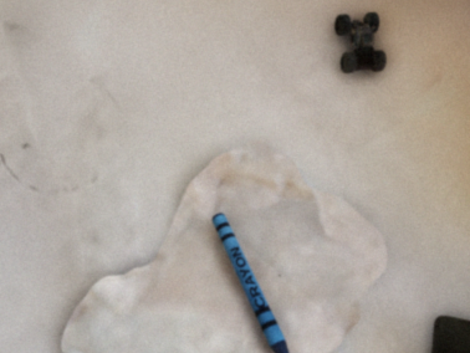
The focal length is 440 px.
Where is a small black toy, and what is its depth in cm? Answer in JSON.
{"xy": [368, 24], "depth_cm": 27.3}
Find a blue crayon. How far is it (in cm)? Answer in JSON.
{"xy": [251, 295], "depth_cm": 21.0}
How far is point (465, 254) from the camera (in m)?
0.260
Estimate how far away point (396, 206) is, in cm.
26.4
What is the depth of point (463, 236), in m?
0.262
